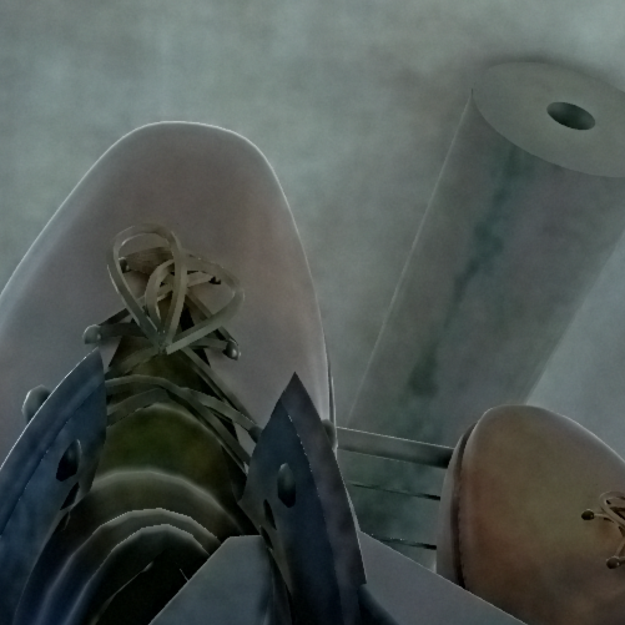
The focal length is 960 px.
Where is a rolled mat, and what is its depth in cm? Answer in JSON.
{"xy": [548, 223], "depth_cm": 53.6}
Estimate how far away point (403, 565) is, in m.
0.093
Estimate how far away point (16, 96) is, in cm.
65.3
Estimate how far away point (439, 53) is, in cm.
60.4
